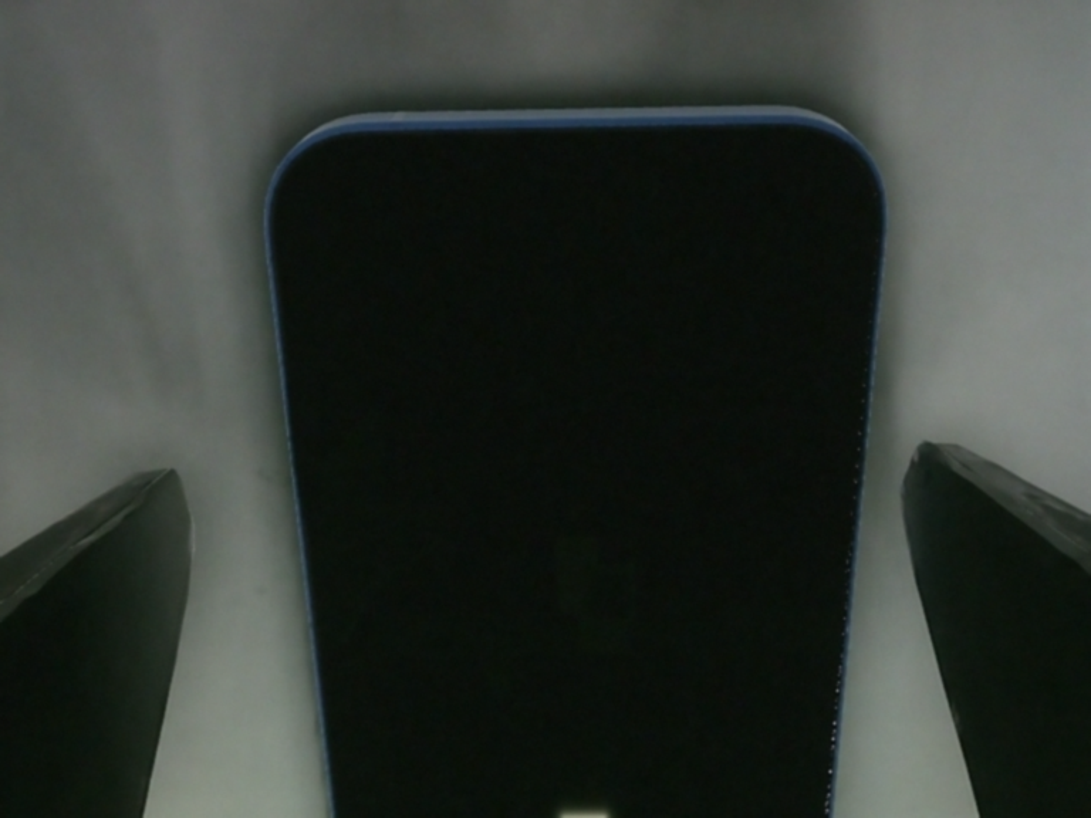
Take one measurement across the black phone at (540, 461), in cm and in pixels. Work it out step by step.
Actual span ≈ 7.0 cm
Edges: (291, 461), (866, 461)
Span in pixels = 866 - 291 = 575 px
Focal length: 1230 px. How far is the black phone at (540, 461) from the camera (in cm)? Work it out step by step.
Distance from the camera = focal length · actual span / span in pixels = 1230 · 7.0 / 575 = 15.0 cm
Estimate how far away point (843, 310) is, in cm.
14.3
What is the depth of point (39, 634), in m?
0.107
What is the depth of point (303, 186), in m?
0.138
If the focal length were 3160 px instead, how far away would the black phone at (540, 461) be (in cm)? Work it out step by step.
Distance from the camera = focal length · actual span / span in pixels = 3160 · 7.0 / 575 = 38.5 cm
